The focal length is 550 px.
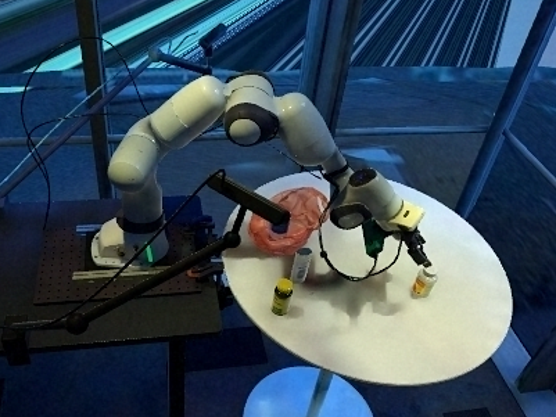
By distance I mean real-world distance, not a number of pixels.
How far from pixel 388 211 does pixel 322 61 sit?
1245mm

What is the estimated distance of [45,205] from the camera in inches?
69.60

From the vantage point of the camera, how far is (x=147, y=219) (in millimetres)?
1492

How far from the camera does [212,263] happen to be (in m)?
1.584

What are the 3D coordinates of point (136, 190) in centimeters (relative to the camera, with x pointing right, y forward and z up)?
(-34.8, 134.5, 4.5)

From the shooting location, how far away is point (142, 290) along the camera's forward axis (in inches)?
41.77

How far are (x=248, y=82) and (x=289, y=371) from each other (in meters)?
1.729

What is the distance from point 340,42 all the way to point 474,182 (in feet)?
3.757

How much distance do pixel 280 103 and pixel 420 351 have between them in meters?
0.771

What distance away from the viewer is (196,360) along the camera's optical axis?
2.621 m

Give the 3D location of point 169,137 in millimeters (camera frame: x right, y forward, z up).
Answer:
(-258, 1308, 168)

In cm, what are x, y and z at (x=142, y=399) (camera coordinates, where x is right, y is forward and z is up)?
(-61.1, 243.1, -86.1)

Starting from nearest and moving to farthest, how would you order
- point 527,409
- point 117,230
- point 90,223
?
point 117,230
point 90,223
point 527,409

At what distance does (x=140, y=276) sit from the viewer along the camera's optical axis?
5.067 feet

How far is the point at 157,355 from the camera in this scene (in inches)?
103.13

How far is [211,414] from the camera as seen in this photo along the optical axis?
2.418 m

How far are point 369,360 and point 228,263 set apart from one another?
19.43 inches

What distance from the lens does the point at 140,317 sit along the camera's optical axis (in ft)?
4.825

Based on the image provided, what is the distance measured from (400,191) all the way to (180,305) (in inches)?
37.54

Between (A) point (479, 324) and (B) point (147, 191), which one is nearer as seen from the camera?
(B) point (147, 191)

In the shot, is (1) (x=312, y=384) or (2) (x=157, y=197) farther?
(1) (x=312, y=384)

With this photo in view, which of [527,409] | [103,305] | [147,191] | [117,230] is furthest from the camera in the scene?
[527,409]

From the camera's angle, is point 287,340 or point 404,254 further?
point 404,254
